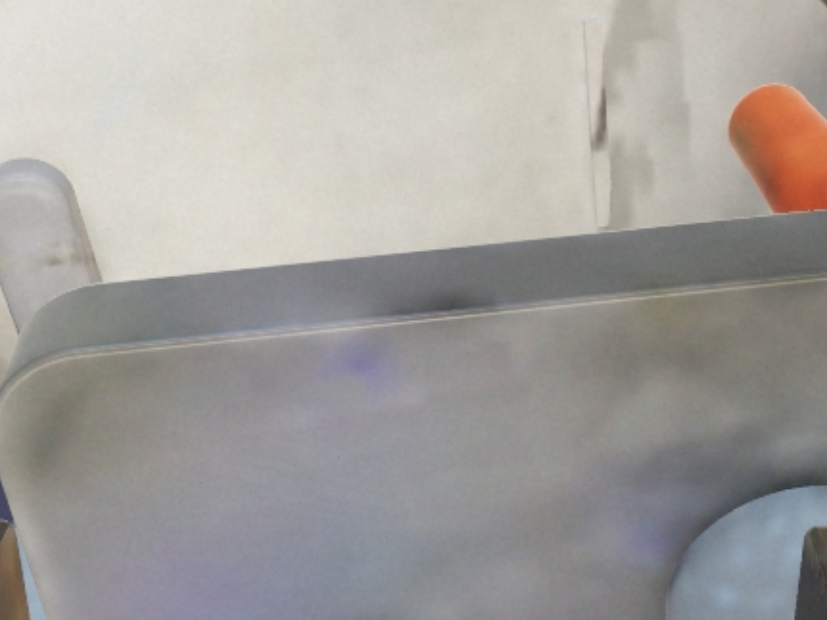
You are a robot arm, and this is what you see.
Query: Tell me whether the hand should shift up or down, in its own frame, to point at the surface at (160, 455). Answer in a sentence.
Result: In the gripper's own frame, pointing straight at the surface at (160, 455) requires the gripper to move down.
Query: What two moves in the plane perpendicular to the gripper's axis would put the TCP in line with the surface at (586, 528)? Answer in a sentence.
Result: The in-plane displacement from the gripper axis to the surface at (586, 528) amounts to 0.026 m to the right and 0.062 m down.
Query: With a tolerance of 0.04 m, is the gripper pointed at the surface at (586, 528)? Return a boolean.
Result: False
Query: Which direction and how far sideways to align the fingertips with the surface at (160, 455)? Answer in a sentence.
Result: I need to move sideways to line up with the surface at (160, 455), and the move is 0.043 m to the left.
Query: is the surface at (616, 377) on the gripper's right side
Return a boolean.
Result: True
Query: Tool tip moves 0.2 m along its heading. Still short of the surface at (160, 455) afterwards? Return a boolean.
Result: False
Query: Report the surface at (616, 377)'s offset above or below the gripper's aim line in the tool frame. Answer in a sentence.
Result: The up/down offset of the surface at (616, 377) from the tool axis, in the gripper's frame, is 0.031 m down.
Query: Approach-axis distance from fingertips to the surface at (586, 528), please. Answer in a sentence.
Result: The approach depth from the fingertips to the surface at (586, 528) is about 0.099 m.
